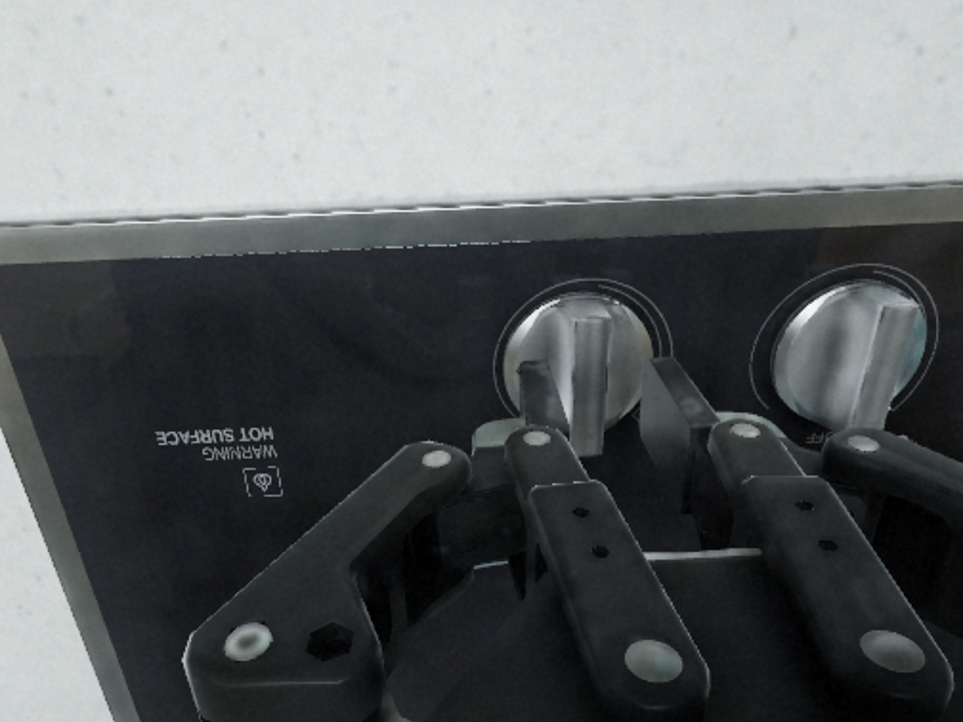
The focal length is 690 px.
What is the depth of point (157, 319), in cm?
18.6
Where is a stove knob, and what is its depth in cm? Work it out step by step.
Location: (851, 325)
Edge pixels: (808, 420), (886, 283)
Apparent size = √((886 − 808)² + (420 − 283)²) = 158 px
Physical size ≈ 4.1 cm
Distance = focal length × physical size / apparent size = 690 × 4.1 / 158 = 17.9 cm
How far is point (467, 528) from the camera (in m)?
0.121
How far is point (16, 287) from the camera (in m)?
0.181
